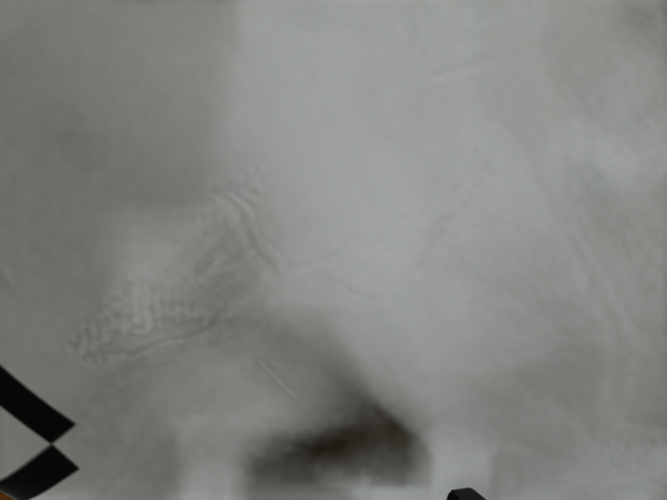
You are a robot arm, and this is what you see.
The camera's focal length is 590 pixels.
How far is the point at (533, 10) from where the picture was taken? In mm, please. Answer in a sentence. The camera's distance to the point at (533, 10) comes out to 82 millimeters.
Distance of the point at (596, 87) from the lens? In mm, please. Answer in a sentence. The photo places the point at (596, 87) at a depth of 85 millimeters.
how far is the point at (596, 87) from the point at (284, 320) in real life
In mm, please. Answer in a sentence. Measured point to point, the point at (284, 320) and the point at (596, 87) are 58 millimeters apart.
